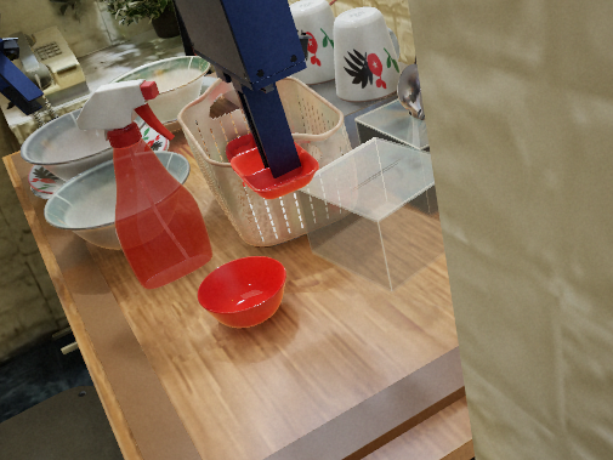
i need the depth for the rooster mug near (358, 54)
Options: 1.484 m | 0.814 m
0.814 m
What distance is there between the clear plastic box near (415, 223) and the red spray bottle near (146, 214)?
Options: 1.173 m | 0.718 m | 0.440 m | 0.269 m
0.269 m
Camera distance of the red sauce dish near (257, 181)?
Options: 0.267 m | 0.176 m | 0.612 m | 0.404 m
0.612 m
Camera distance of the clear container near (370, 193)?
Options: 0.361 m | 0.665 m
0.665 m
